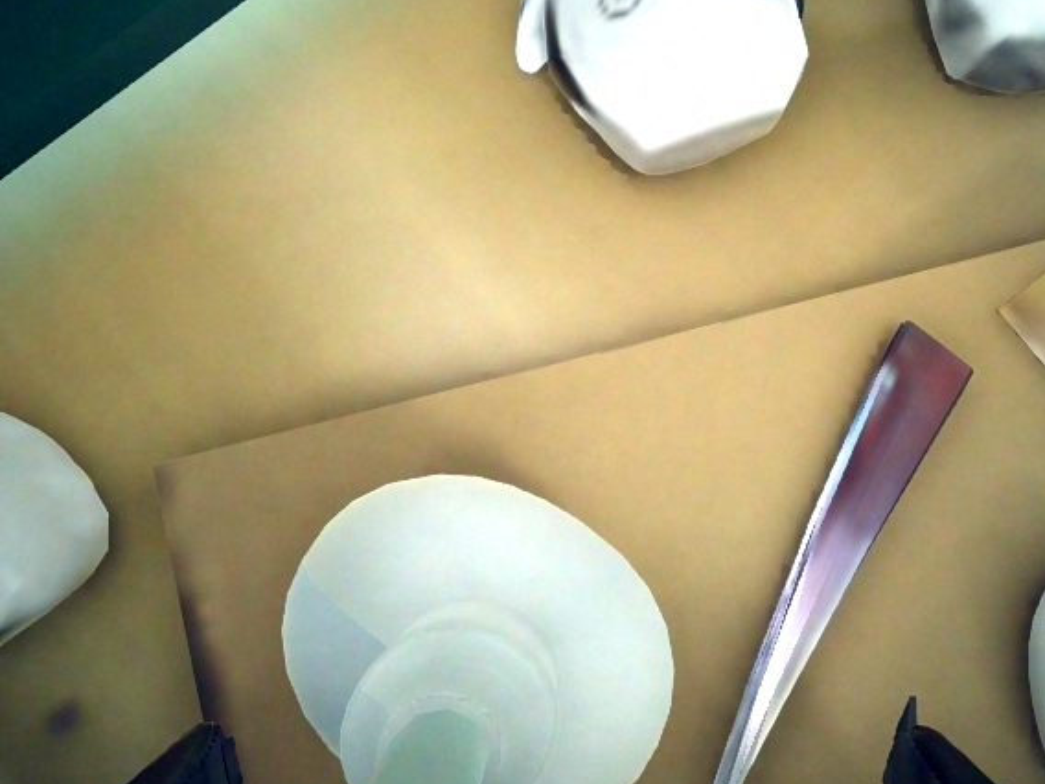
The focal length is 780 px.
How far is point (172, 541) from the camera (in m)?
0.131
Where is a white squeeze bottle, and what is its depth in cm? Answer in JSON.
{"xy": [549, 613], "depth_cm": 7.4}
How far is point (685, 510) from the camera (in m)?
0.136
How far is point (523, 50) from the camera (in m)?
0.156
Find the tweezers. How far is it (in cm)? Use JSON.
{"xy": [834, 540], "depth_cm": 13.0}
